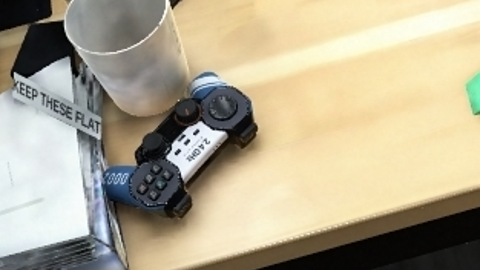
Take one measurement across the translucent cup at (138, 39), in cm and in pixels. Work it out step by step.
Physical size: about 8.7 cm
Endpoints: (88, 65), (174, 22)
Apparent size = sqrt((174 - 88)^2 + (65 - 22)^2) = 96 px
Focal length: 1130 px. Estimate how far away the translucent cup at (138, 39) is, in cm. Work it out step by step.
Depth = focal length * physical size / apparent size = 1130 * 8.7 / 96 = 102.4 cm
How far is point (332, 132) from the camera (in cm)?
105.4
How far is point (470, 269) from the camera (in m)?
2.054
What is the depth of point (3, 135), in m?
1.048
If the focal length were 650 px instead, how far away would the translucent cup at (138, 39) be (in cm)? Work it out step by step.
Depth = focal length * physical size / apparent size = 650 * 8.7 / 96 = 58.9 cm
